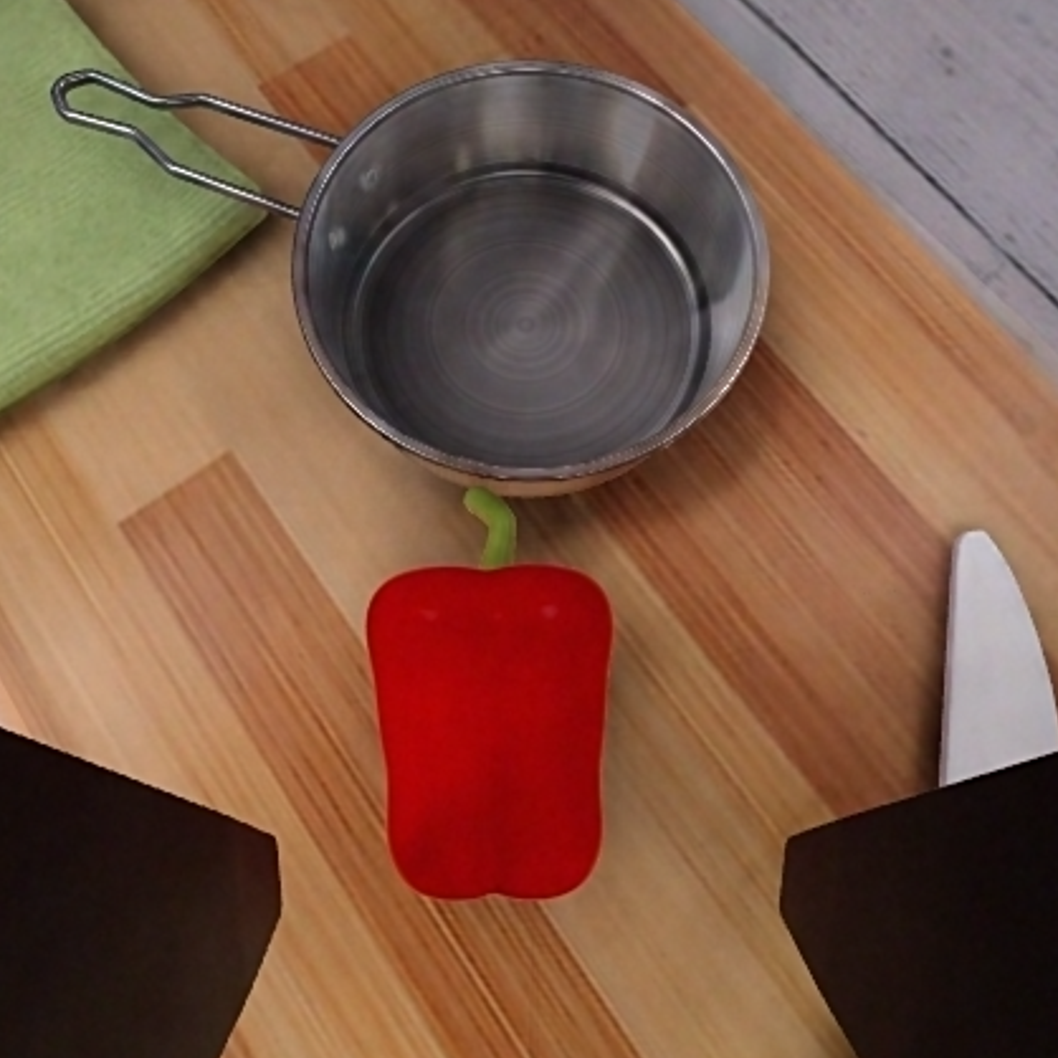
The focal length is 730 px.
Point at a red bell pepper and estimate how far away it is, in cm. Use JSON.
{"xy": [532, 818], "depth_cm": 11.3}
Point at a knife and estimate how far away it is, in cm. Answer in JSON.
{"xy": [993, 709], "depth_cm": 15.0}
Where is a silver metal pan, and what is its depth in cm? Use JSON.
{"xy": [573, 239], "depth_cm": 18.2}
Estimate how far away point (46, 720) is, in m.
0.156
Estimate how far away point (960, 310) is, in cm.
17.8
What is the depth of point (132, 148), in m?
0.177
